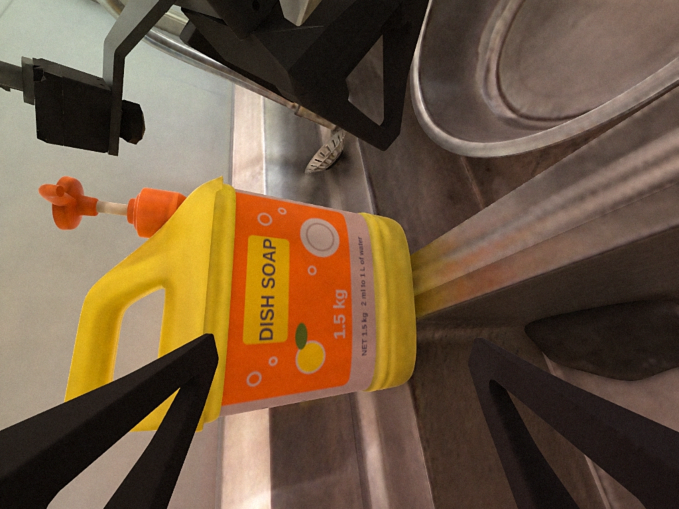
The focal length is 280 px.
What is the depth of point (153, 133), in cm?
38.4
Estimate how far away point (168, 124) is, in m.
0.402
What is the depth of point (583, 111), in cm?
32.0
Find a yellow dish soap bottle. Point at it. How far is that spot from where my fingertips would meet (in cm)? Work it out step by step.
Where the fingertips would meet: at (343, 348), depth ~ 10.8 cm
Yellow dish soap bottle: at (323, 290), depth ~ 19.4 cm
Forward = object depth - fingertip depth = 19.4 - 10.8 = 8.6 cm
Right of the fingertips ~ -1.3 cm
Down from the fingertips ~ -1.1 cm
Straight-line distance = sqrt(forward**2 + right**2 + down**2) = sqrt(8.6**2 + (-1.3)**2 + (-1.1)**2) = 8.8 cm
